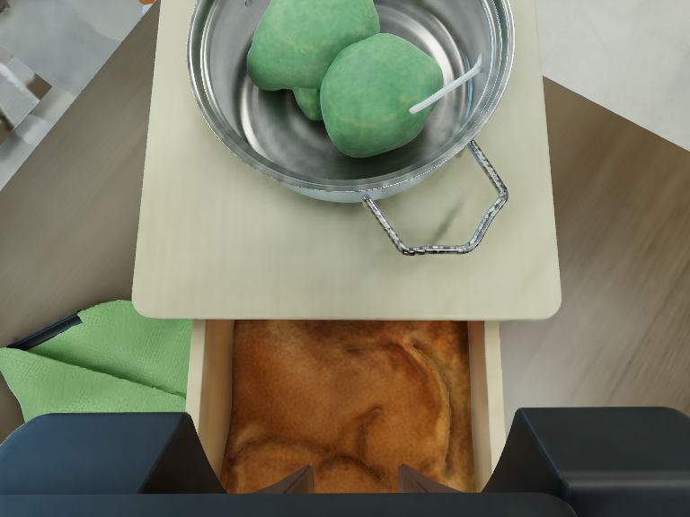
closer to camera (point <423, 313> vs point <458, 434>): point <423, 313>
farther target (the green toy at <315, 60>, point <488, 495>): the green toy at <315, 60>
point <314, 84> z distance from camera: 0.140 m
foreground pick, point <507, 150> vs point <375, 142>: point <375, 142>
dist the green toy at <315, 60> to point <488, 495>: 0.127 m
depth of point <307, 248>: 0.147 m
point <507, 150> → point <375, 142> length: 0.053 m
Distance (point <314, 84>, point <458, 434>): 0.141 m
